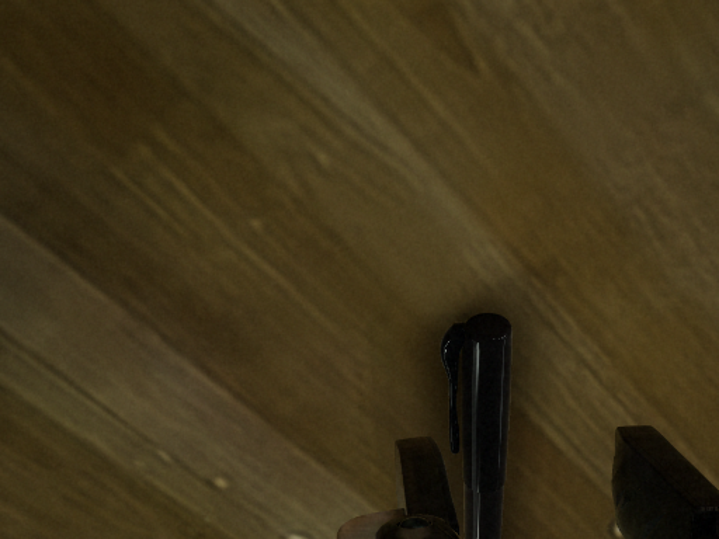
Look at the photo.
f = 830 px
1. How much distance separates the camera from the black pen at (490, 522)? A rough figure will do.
Roughly 0.23m.
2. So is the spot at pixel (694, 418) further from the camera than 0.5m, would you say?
No.
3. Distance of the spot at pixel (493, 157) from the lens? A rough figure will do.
Roughly 0.19m.
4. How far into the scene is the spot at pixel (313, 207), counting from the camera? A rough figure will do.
Roughly 0.19m.
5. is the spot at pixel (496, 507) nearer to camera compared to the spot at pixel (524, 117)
No.
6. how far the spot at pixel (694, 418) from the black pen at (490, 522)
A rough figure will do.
Roughly 0.06m.
